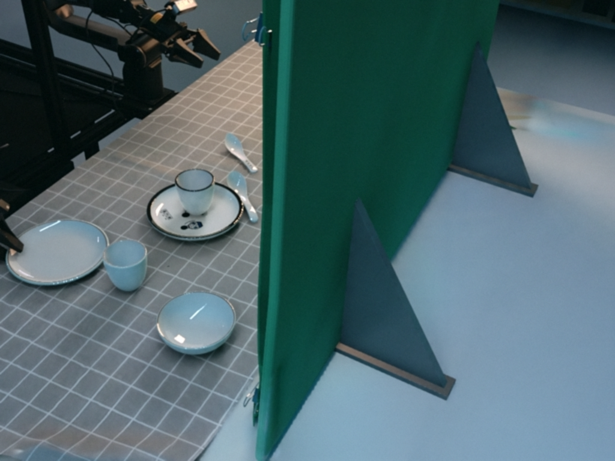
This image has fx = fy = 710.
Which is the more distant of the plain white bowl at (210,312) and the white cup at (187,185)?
the white cup

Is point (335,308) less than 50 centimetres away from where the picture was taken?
no

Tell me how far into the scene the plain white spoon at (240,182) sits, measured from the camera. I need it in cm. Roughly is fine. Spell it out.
one hundred forty-eight centimetres

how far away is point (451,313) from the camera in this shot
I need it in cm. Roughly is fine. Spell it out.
one hundred twenty-three centimetres

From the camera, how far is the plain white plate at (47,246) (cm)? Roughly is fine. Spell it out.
one hundred thirty-one centimetres

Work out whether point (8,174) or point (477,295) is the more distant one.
point (8,174)

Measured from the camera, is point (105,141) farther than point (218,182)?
yes

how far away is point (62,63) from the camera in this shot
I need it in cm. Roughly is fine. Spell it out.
one hundred ninety-four centimetres

